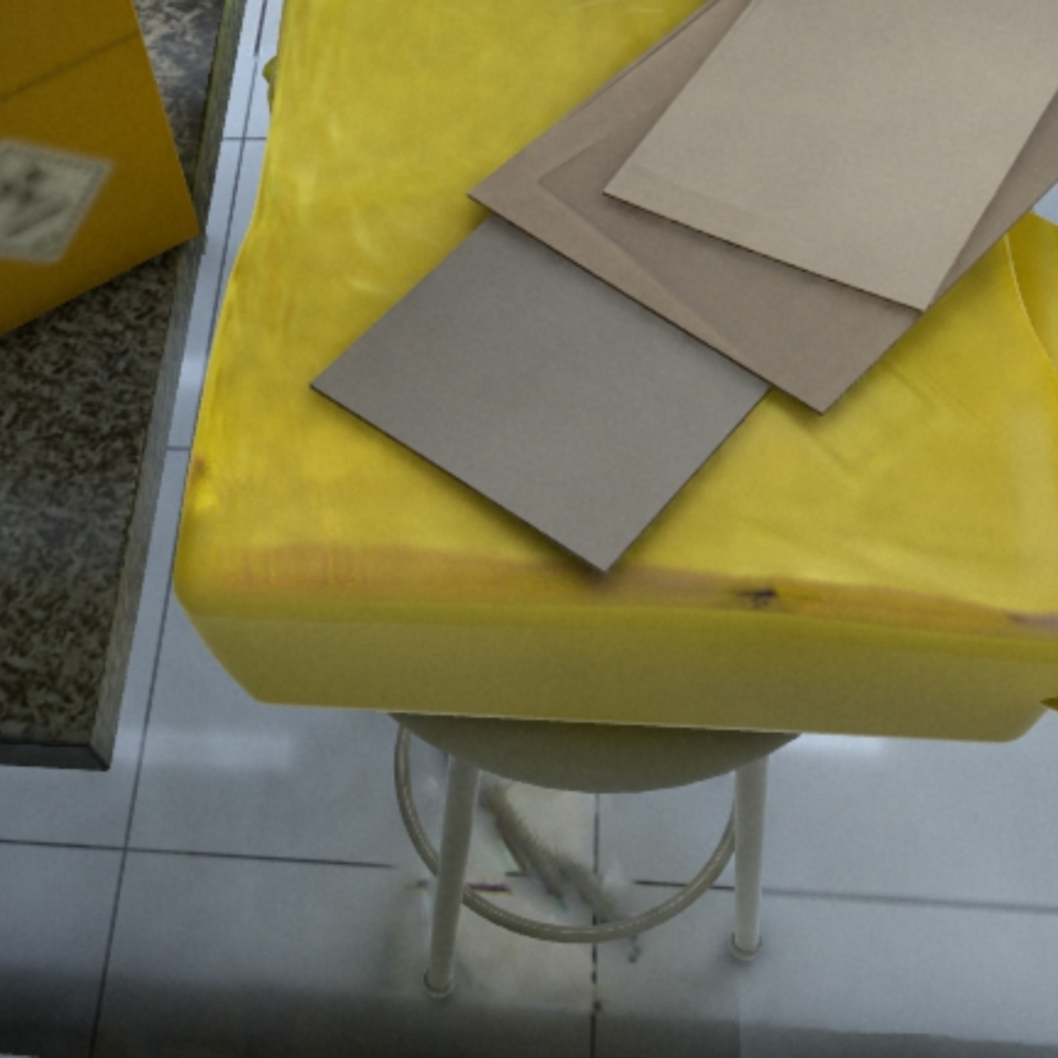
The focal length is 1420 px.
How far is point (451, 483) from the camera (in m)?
0.600
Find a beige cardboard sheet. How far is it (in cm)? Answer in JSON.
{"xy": [745, 150], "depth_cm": 67.3}
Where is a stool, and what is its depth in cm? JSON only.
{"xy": [684, 755], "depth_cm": 70.0}
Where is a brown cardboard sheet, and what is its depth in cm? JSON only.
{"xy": [628, 246], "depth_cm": 65.0}
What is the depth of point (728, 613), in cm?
57.3
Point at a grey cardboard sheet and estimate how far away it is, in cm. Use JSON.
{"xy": [495, 319], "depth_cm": 63.9}
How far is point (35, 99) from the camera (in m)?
0.664
